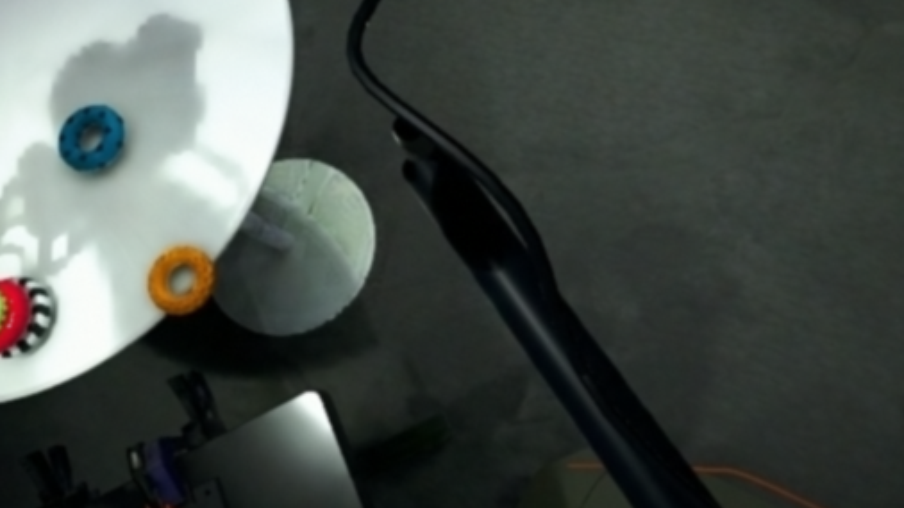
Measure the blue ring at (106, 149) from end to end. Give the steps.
Physical size ~ 9.6 cm
Opposite edges: (92, 105), (92, 171)
Size in pixels = 171 - 105 = 66 px
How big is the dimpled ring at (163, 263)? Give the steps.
Physical size ~ 8.5 cm
Opposite edges: (181, 247), (181, 314)
Size in pixels = 314 - 247 = 67 px
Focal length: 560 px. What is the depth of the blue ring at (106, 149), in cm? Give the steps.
Depth = focal length * physical size / size in pixels = 560 * 9.6 / 66 = 81.5 cm
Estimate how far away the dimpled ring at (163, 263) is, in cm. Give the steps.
Depth = focal length * physical size / size in pixels = 560 * 8.5 / 67 = 71.0 cm
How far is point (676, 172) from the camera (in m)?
1.70
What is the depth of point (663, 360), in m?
1.57
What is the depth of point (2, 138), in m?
0.83
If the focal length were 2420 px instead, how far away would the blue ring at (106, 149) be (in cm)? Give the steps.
Depth = focal length * physical size / size in pixels = 2420 * 9.6 / 66 = 352.0 cm
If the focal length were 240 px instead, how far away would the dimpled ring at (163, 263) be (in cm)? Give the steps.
Depth = focal length * physical size / size in pixels = 240 * 8.5 / 67 = 30.4 cm
